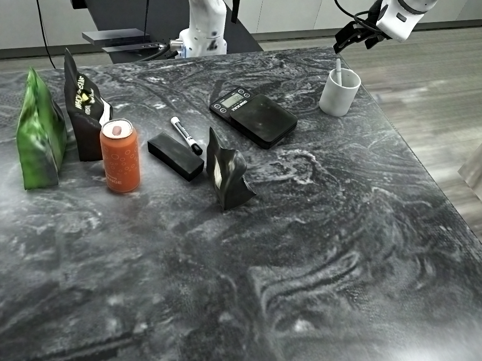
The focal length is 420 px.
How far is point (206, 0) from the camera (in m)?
1.178
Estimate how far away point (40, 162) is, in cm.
78.1
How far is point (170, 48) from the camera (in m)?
1.391
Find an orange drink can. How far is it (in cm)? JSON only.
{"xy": [121, 180], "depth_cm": 80.4}
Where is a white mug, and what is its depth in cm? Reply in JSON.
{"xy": [336, 102], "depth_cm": 105.6}
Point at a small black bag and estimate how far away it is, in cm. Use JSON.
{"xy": [238, 192], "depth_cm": 81.2}
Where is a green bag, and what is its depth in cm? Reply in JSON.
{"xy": [35, 128], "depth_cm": 73.9}
